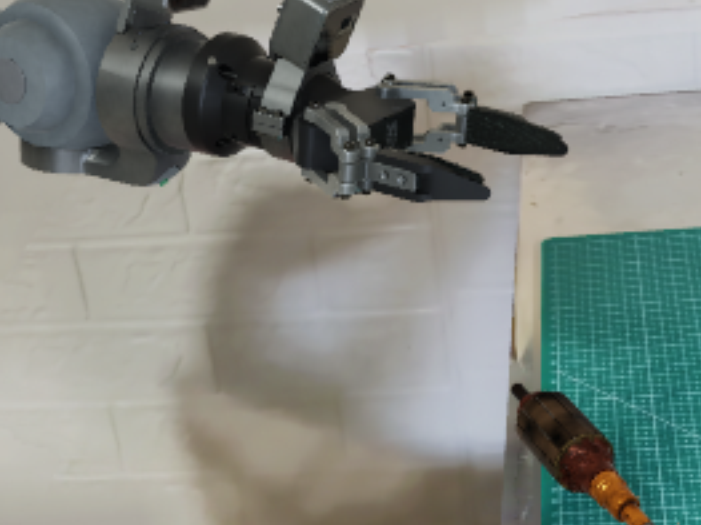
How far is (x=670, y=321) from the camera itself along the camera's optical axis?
952 mm

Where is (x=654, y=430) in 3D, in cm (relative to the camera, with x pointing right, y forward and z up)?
(15.6, 85.9, -8.7)

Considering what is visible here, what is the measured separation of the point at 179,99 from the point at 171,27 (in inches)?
1.91

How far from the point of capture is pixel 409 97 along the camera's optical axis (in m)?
0.919

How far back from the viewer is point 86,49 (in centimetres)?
95.2

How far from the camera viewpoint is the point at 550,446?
815 mm

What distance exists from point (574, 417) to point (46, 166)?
0.355m

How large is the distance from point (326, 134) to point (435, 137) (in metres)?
0.086

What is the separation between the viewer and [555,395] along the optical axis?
84.3cm

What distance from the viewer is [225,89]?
913 millimetres

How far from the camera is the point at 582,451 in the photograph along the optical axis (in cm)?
80.3

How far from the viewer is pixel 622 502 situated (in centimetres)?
77.3

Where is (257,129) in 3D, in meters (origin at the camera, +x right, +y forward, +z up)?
(-0.049, 0.897, 0.070)

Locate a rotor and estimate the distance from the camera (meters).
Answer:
(561,435), 0.813 meters
